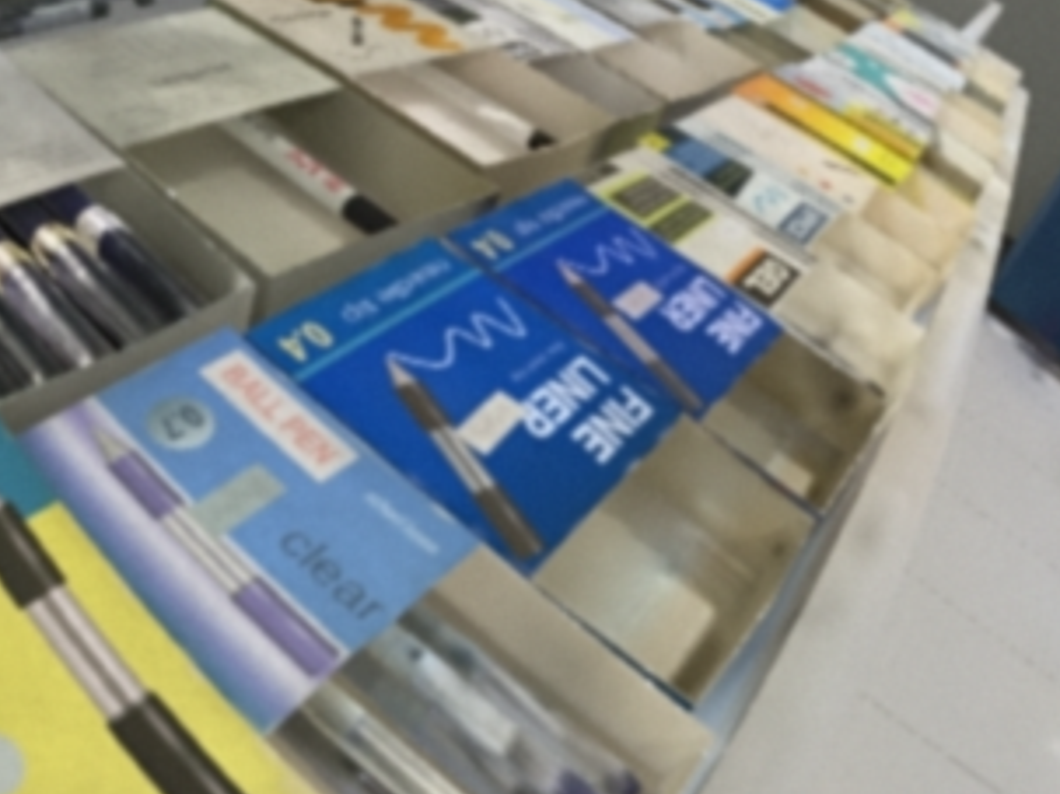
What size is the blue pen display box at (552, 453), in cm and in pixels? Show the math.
Actual size: about 14.8 cm
Endpoints: (343, 282), (758, 622)
Size in pixels = sqrt((758 - 343)^2 + (622 - 282)^2) = 536 px
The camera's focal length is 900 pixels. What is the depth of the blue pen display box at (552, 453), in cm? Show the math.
Depth = focal length * actual size / size in pixels = 900 * 14.8 / 536 = 24.9 cm
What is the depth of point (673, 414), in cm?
24.1
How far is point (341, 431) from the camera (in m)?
0.206
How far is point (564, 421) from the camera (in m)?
0.227
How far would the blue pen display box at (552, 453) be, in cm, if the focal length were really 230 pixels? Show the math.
Depth = focal length * actual size / size in pixels = 230 * 14.8 / 536 = 6.4 cm
